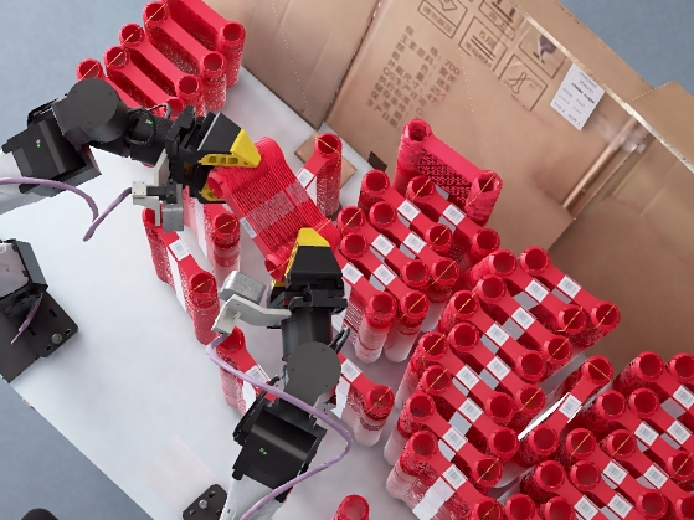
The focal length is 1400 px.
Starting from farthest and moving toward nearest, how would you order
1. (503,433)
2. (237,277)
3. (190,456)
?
1. (190,456)
2. (503,433)
3. (237,277)

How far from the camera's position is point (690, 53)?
3.002 metres

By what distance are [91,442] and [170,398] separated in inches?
5.09

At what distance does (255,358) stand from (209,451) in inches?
5.96

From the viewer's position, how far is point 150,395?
6.705 feet

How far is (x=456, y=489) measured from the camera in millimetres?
1700

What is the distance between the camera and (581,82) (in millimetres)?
1749

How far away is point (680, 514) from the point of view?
66.86 inches

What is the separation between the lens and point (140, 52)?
1.993 m

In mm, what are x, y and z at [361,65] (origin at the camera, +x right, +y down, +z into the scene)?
(22, -282, 2022)

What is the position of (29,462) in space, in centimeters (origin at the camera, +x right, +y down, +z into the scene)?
(-62.0, 39.5, 273.1)

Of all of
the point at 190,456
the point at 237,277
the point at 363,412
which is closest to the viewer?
the point at 237,277

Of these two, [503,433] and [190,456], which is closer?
[503,433]

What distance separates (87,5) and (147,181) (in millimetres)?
973

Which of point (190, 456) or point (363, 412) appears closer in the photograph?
point (363, 412)

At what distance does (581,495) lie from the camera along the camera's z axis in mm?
1704

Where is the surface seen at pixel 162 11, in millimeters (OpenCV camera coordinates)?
(-269, -361, 2031)

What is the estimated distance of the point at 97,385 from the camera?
80.45 inches

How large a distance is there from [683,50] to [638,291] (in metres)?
1.236

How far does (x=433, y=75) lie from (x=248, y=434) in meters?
0.669

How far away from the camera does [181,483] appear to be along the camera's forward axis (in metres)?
2.015

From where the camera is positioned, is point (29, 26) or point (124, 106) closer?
point (124, 106)

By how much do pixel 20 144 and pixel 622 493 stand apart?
2.735ft
